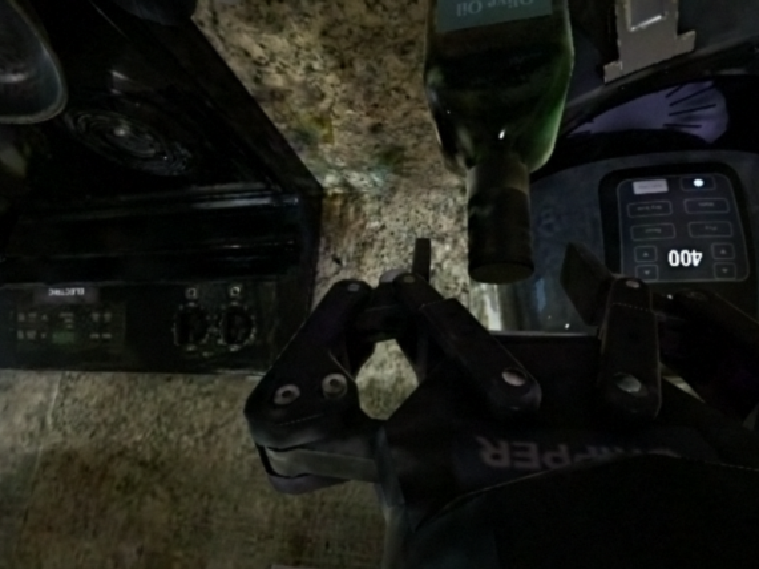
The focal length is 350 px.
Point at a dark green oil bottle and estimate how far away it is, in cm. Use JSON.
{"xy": [477, 128], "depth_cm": 16.5}
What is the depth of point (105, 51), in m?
0.34
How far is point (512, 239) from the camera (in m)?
0.15
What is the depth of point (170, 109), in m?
0.41
